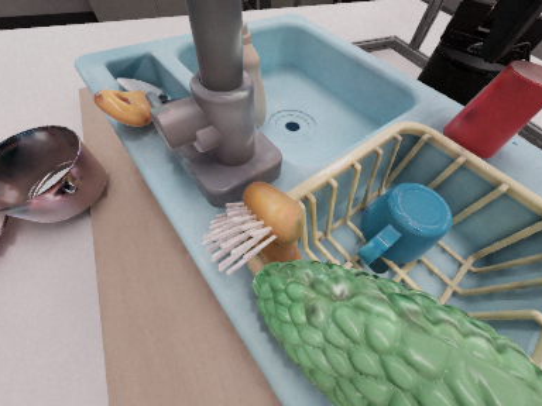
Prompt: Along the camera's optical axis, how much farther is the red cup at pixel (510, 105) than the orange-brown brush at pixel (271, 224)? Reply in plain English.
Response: The range offset of the red cup at pixel (510, 105) beyond the orange-brown brush at pixel (271, 224) is 41 mm.

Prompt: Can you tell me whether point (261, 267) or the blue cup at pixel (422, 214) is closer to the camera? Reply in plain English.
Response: Point (261, 267) and the blue cup at pixel (422, 214) differ in depth, and the closer of them is point (261, 267).

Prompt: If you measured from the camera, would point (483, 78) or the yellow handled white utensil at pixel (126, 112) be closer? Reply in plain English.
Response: Of point (483, 78) and the yellow handled white utensil at pixel (126, 112), nearest the camera position is the yellow handled white utensil at pixel (126, 112).

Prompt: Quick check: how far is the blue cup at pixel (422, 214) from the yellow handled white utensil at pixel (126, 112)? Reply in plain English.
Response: The blue cup at pixel (422, 214) and the yellow handled white utensil at pixel (126, 112) are 202 mm apart.

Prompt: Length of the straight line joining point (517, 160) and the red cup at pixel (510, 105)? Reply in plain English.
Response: The distance of point (517, 160) from the red cup at pixel (510, 105) is about 59 mm.

